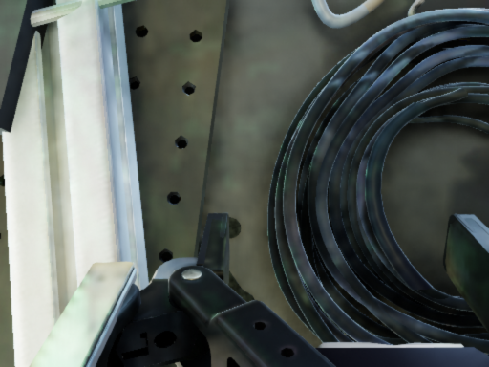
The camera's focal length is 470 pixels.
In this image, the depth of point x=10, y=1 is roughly 17.0 cm.
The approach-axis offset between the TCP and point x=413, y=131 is 6.4 cm.
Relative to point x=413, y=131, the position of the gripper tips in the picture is lower.
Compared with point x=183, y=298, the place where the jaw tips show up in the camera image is higher.
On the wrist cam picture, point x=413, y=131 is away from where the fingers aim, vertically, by 1.9 cm up.
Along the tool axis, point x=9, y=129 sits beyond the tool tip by 1.2 cm.
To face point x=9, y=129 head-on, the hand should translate 11.9 cm to the left and 3.2 cm up.
